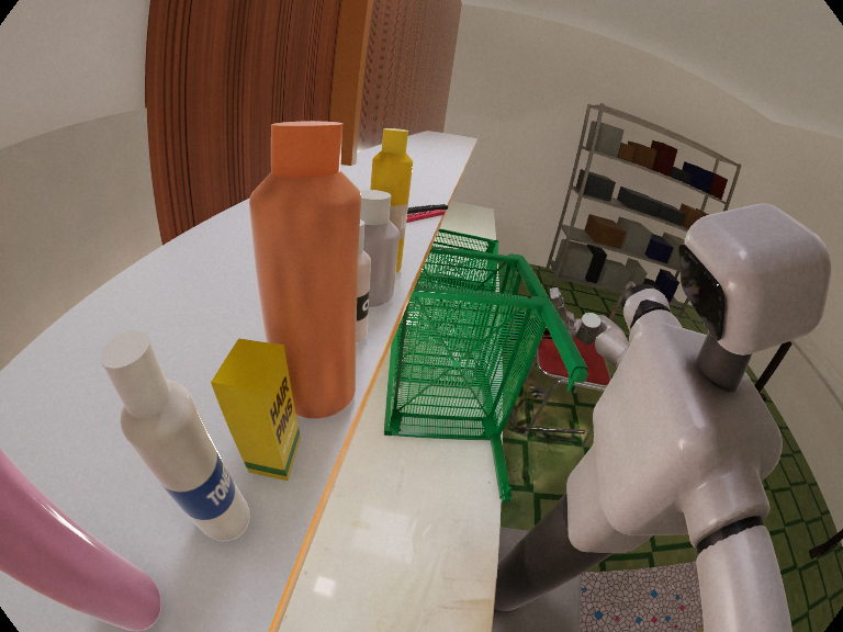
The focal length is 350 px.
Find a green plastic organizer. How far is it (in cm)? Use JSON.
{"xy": [515, 260], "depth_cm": 75.5}
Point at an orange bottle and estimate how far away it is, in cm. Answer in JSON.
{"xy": [305, 159], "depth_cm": 11.9}
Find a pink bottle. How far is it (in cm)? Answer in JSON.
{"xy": [138, 589], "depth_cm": 7.2}
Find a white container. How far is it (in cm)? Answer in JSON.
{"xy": [191, 471], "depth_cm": 8.8}
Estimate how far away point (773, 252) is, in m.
0.195
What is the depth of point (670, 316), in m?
0.484
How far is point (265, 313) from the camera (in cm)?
15.3
